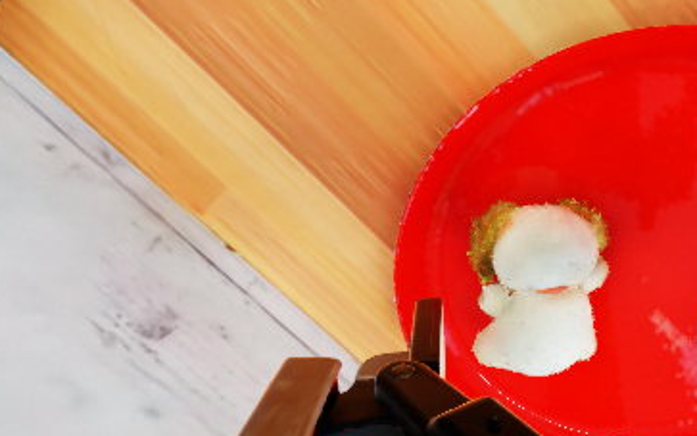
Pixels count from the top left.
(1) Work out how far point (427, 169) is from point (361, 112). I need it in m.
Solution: Around 0.037 metres, point to point.
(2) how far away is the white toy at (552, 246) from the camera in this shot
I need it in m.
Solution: Roughly 0.163 metres.
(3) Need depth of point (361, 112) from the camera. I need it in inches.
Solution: Approximately 8.1 inches.
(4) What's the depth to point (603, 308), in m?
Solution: Maybe 0.200 metres.
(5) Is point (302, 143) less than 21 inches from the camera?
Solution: yes
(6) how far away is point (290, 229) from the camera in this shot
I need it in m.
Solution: Around 0.233 metres.
